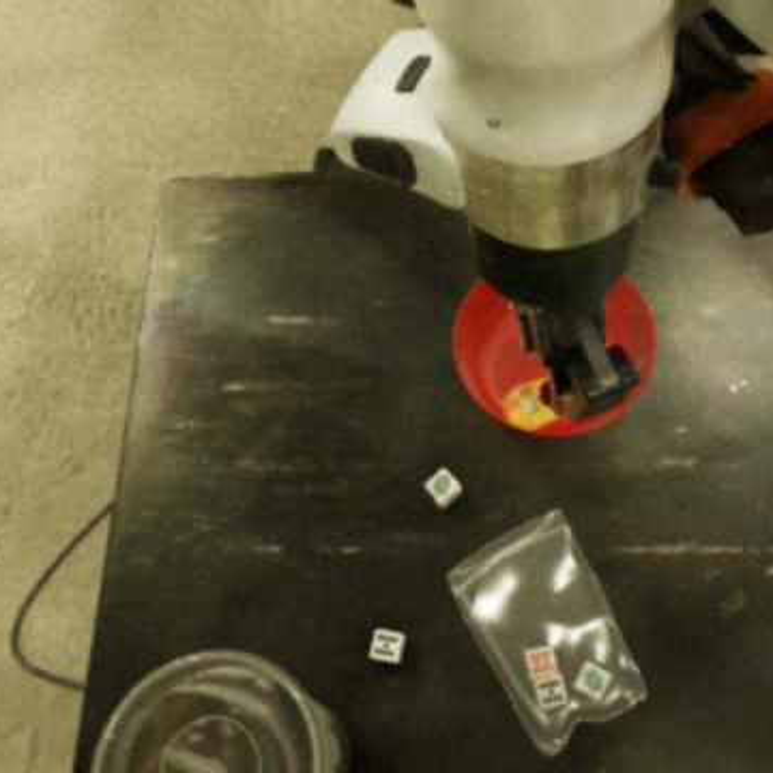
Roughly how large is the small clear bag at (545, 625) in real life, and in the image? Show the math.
Actual size ~ 11.3 cm
Edges: (498, 539), (598, 721)
Apparent size = sqrt((598 - 498)**2 + (721 - 539)**2) = 208 px
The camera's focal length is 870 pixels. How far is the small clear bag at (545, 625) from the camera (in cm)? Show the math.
Depth = focal length * actual size / apparent size = 870 * 11.3 / 208 = 47.3 cm
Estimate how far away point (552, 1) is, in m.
0.24
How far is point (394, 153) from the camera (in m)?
0.34
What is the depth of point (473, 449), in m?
0.54
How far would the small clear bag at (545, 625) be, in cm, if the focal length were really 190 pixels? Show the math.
Depth = focal length * actual size / apparent size = 190 * 11.3 / 208 = 10.3 cm
